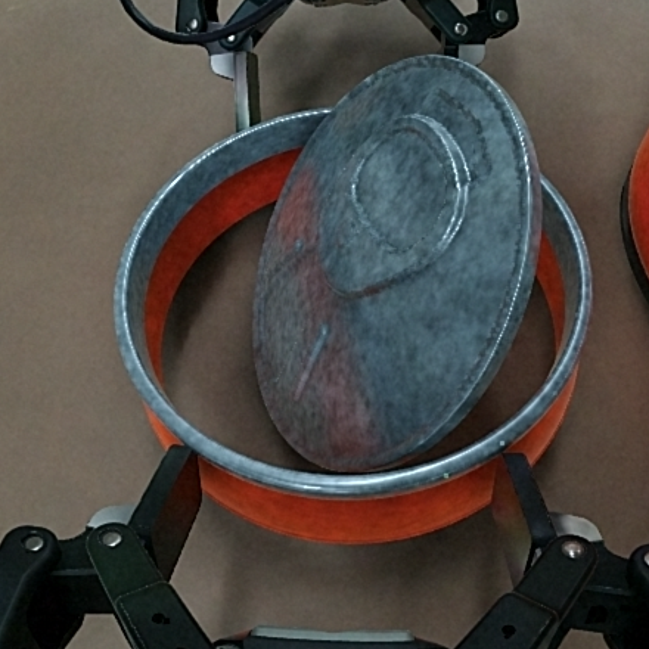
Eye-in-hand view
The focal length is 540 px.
Question: I need to know: is the spot at pixel (28, 646) over 50 mm from the camera? Format: JSON
Answer: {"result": true}

Question: Does the spot at pixel (351, 331) appear deeper in the image than the spot at pixel (165, 503)? Format: JSON
Answer: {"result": true}

Question: Estimate the distance between the camera and the spot at pixel (192, 173). Give it in millimeters. Format: JSON
Answer: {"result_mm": 208}

